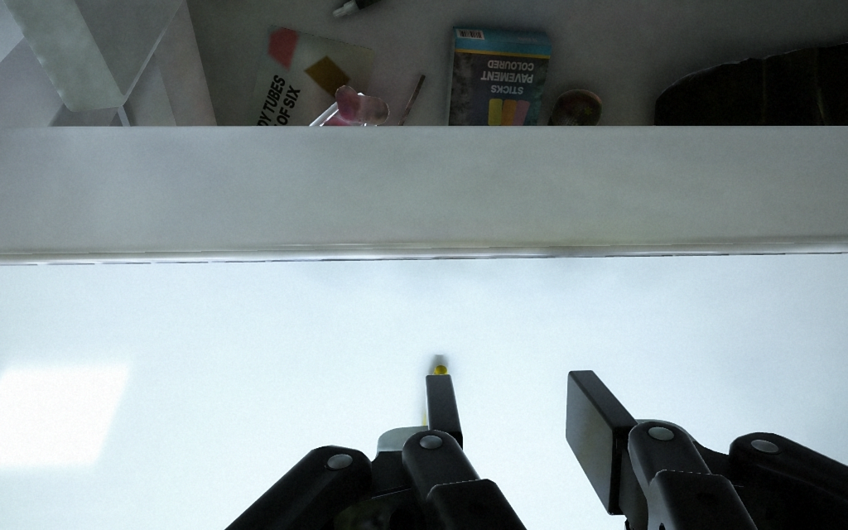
What's the along-axis gap between the gripper tips and the point at (77, 130)?
1: 2.1 inches 2: 3.6 inches
1: 2.1 inches
quick check: the point at (378, 201) left or right of the tool tip
1: right 2: left
2: left
The gripper needs to line up with the point at (77, 130); what side-to-side move does that take?
1: right: 5.5 inches 2: left: 5.5 inches
2: left: 5.5 inches
What's the straight-line gap from fingertip to the point at (613, 151)?
1: 3.7 inches 2: 2.1 inches 3: 0.7 inches 4: 1.2 inches
1: 3.7 inches
How much do I need to move up or down, in my own frame, to center the gripper on the point at (77, 130)?
1: up: 3.0 inches 2: down: 3.0 inches
1: up: 3.0 inches
In its own camera frame, must the tool tip rise or drop to point straight at the point at (378, 201)?
1: up 2: down
1: up
